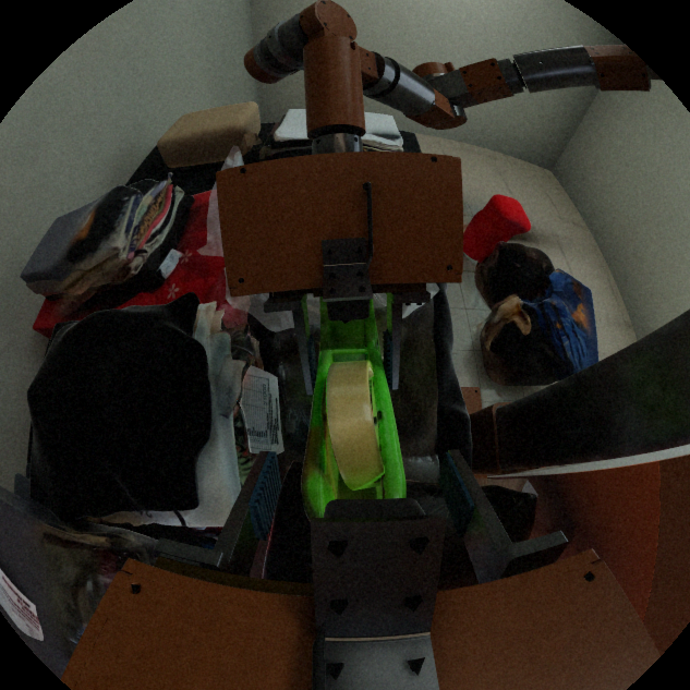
Between the blue cloth at (570, 338) and the black folded garment at (92, 407), the more distant from the lens is the blue cloth.
The distance from the camera to pixel (60, 420) comes out to eighteen centimetres.
Depth-wise, of pixel (120, 388) and pixel (343, 339), the nearer is pixel (120, 388).
